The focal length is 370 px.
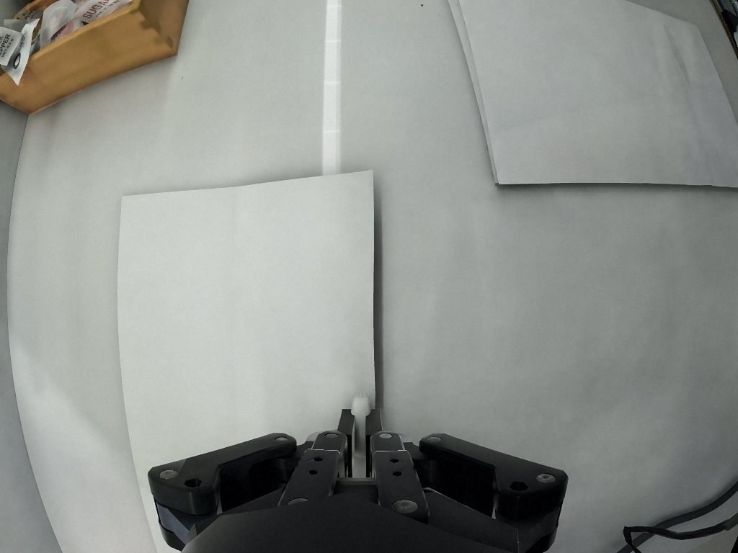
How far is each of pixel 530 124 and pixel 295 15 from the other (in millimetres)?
181

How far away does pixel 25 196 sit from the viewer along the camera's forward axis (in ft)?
0.705

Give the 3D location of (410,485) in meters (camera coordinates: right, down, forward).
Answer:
(0.011, 0.056, 0.086)

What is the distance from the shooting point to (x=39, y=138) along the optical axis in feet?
0.710

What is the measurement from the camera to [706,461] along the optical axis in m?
0.196

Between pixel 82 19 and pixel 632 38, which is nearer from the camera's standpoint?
pixel 82 19

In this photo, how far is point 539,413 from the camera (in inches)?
7.96

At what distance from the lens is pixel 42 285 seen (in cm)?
21.1

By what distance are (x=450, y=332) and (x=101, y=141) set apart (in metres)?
0.284

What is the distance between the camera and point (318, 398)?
0.610 feet

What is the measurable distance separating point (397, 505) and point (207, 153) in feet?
0.725

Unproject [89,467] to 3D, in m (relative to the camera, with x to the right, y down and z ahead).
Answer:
(-0.225, 0.154, 0.206)

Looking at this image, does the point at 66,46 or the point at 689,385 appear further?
the point at 689,385

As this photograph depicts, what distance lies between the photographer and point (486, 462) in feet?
0.340

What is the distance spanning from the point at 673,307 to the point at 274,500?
277 mm

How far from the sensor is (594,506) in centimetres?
19.8

